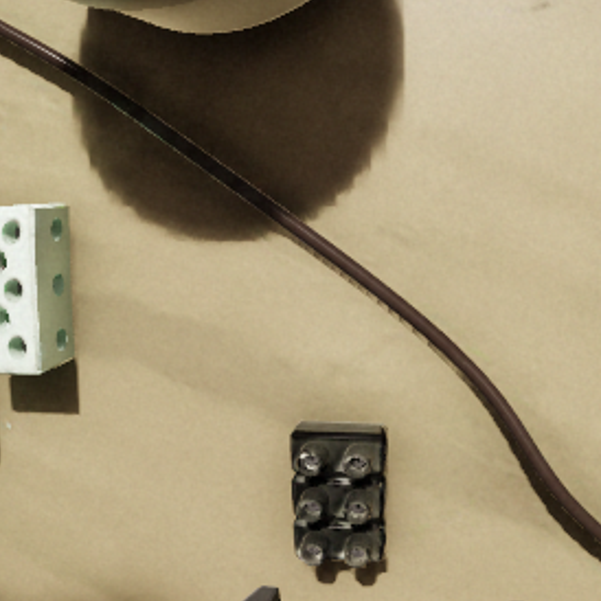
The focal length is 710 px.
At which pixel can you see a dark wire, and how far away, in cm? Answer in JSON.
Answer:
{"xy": [130, 110], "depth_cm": 15.4}

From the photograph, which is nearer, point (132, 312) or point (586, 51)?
point (586, 51)

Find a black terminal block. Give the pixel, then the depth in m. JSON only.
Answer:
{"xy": [349, 455], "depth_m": 0.144}

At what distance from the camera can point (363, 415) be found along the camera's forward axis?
160 mm

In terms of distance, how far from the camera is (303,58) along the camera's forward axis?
153 mm

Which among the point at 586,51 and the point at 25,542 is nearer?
the point at 586,51

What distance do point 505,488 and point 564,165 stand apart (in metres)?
0.07

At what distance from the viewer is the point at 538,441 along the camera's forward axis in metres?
0.15

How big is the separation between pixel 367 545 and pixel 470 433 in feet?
0.11

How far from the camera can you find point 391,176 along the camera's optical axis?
152 mm

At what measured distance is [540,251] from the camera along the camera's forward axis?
148 mm

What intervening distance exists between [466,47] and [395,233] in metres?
0.04

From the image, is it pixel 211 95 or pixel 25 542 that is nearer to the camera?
pixel 211 95

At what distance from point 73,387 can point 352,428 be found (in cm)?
7.1

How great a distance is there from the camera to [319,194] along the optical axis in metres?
0.16

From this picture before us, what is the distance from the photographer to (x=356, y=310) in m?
0.16

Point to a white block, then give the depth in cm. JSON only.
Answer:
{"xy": [25, 284], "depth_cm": 15.1}

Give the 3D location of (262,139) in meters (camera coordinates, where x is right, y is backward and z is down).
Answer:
(-0.009, -0.156, -0.036)

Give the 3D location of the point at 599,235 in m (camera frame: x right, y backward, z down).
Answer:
(0.064, -0.145, -0.016)

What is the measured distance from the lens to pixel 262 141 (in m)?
0.16
